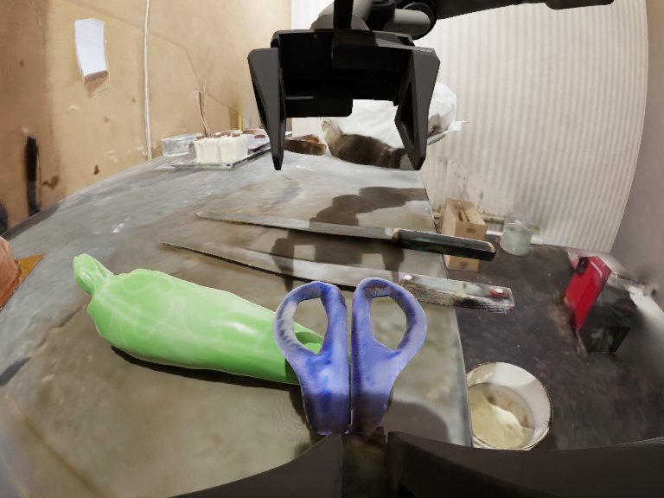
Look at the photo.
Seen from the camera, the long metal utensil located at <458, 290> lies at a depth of 21.8 cm.
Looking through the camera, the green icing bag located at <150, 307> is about 14.2 cm away.
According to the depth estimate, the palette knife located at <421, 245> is 29.7 cm from the camera.
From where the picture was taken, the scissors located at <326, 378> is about 8.1 cm away.
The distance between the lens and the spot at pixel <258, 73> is 15.3 cm.
